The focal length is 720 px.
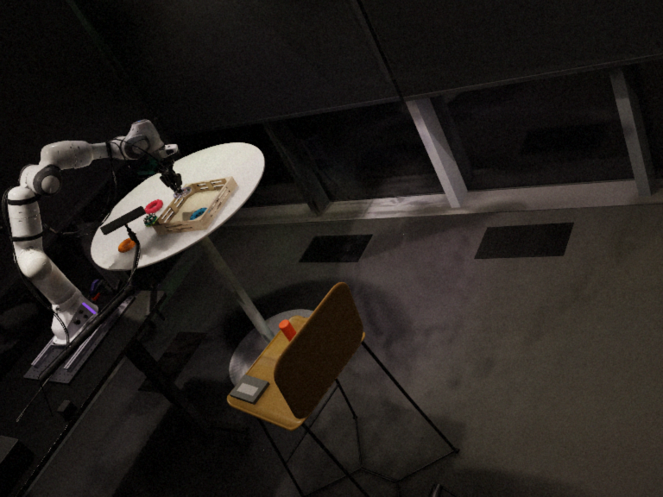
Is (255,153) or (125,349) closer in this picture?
(125,349)

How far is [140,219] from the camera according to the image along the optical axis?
3372mm

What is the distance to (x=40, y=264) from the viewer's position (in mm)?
2746

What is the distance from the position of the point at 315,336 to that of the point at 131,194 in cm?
174.3

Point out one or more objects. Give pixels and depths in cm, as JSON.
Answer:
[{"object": "chair", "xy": [312, 377], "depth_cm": 235.1}, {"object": "wooden tray", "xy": [213, 200], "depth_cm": 306.5}]

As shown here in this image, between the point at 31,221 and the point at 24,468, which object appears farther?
the point at 31,221

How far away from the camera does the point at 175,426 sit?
3710 mm

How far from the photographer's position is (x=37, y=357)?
2.97m

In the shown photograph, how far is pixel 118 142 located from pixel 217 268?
0.84 meters

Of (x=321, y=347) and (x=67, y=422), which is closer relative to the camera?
(x=321, y=347)

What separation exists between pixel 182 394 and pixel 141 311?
0.64 metres

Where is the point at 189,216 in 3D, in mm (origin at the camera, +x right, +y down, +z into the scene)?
(-623, -142, 3170)

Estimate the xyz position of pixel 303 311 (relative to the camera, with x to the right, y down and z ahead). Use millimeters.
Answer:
(-159, 354, 4088)

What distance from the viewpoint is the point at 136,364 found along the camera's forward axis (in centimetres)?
326.2

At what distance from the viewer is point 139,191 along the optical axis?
3.63m

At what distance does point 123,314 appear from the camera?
3000 millimetres

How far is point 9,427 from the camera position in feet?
9.03

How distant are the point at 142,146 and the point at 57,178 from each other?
0.39m
